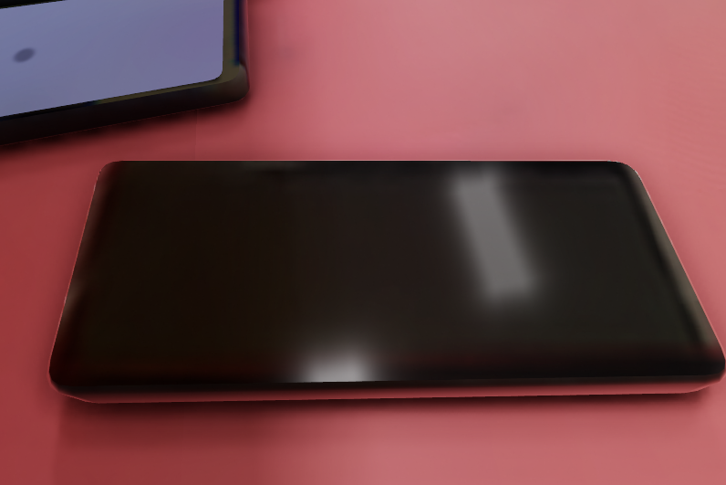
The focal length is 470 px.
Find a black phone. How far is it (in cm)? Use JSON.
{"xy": [386, 285], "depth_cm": 11.9}
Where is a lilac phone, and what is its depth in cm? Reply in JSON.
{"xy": [123, 59], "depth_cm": 17.3}
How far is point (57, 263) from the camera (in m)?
0.143
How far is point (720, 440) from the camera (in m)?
0.112
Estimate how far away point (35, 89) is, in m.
0.166
